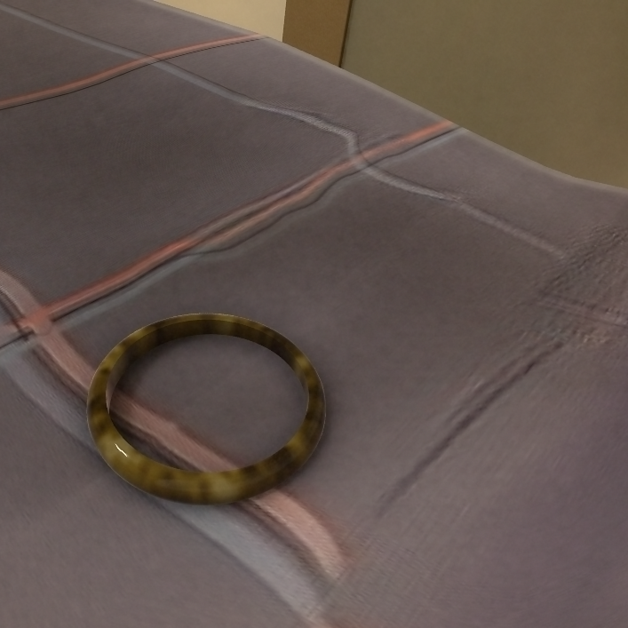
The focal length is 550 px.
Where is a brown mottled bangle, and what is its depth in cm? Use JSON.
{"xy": [173, 481], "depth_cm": 12.9}
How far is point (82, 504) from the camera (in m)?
0.130
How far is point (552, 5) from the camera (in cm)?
109.8
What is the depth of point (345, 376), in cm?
16.3
